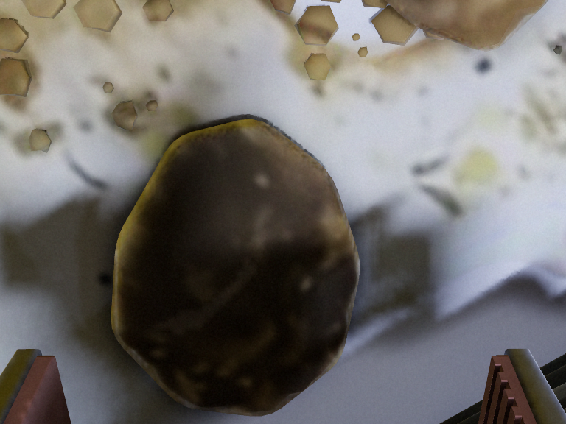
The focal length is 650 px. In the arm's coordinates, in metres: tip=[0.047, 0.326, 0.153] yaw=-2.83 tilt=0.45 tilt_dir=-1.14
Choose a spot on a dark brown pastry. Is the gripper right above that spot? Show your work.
Dark brown pastry: at (246, 266)
Where the gripper would land: (292, 289)
Error right in the picture ≈ -0.014 m
Error up in the picture ≈ 0.007 m
Picture right, in the arm's axes = (cos(yaw), sin(yaw)) = (cos(-2.83), sin(-2.83)) = (-0.952, -0.307)
Picture up, in the arm's axes = (-sin(yaw), cos(yaw)) = (0.307, -0.952)
Move = error right × picture right + error up × picture up = -0.014 × (-0.952, -0.307) + 0.007 × (0.307, -0.952) = (0.015, -0.002) m
New position = tip + move = (0.047, 0.326) + (0.015, -0.002) = (0.062, 0.324) m
Distance to move = √(0.015² + (-0.002)²) = 0.015 m
Lined up (within 0.02 m)? 0.015 < 0.02, so yes
